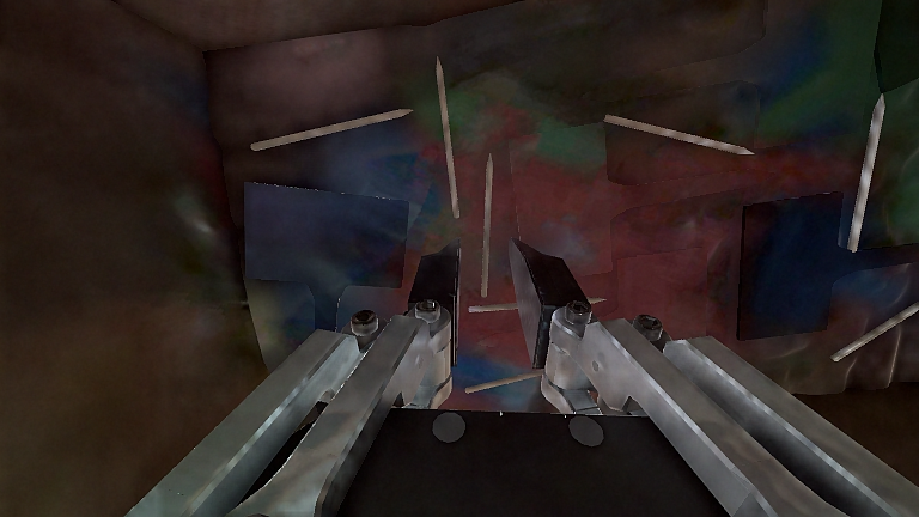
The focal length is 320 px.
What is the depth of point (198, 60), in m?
0.112
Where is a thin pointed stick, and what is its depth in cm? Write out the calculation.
Pixel: (863, 188)
Edges: (852, 250), (882, 93)
Span in the image = √((882 - 852)² + (250 - 93)²) = 160 px
Actual span ≈ 6.1 cm
Depth = focal length · actual span / span in the image = 320 · 6.1 / 160 = 12.2 cm
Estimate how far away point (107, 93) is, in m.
0.084
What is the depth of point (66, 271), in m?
0.079
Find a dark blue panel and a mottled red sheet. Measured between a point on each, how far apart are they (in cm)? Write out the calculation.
Dark blue panel: pixel (330, 239), depth ≈ 12.9 cm
Mottled red sheet: pixel (573, 214), depth ≈ 13.3 cm
Gap across the image ≈ 10.1 cm
Depth gap = 13.3 - 12.9 = 0.4 cm
Straight-line distance = √(gap across the image² + depth gap²) = √(10.1² + 0.4²) = 10.1 cm
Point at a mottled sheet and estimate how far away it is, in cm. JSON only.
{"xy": [791, 81], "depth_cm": 11.8}
